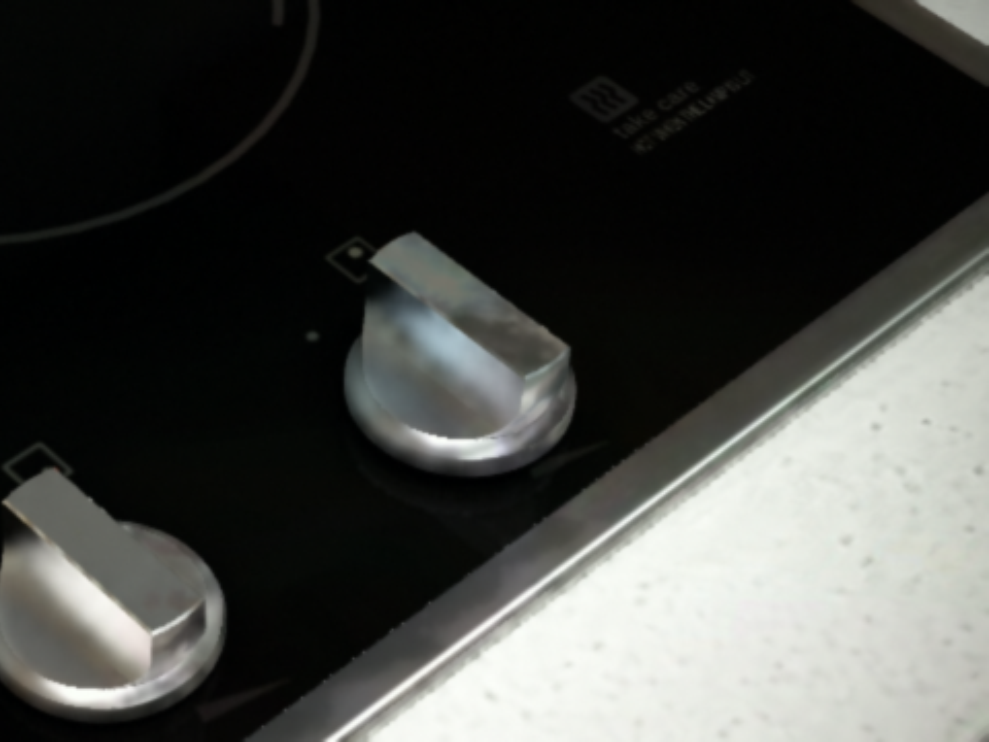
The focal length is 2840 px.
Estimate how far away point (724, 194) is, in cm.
55.2
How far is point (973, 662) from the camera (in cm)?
48.4
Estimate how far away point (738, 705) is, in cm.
47.6
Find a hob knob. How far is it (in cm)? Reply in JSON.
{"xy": [87, 656], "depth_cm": 45.8}
